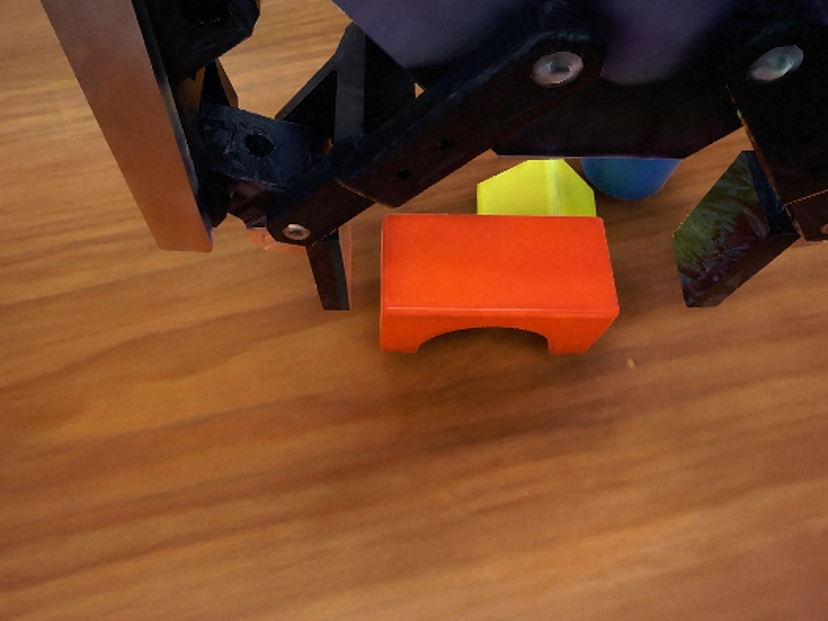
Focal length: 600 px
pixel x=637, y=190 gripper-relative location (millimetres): right by 48, up by 42, forward by 9
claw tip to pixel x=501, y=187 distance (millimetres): 42
